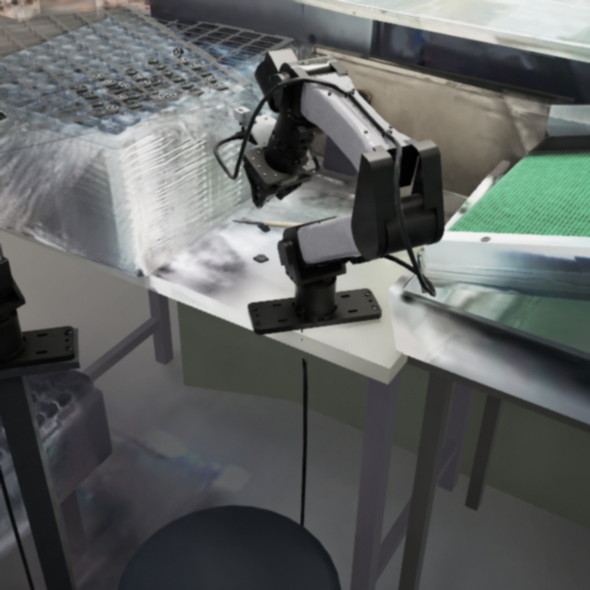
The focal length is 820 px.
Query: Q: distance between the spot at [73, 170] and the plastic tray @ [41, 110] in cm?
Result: Around 11cm.
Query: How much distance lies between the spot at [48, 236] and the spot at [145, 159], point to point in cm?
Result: About 26cm.
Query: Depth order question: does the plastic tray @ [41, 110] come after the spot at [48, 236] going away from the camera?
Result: No.
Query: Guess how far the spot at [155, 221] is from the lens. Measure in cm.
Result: Looks like 132cm.
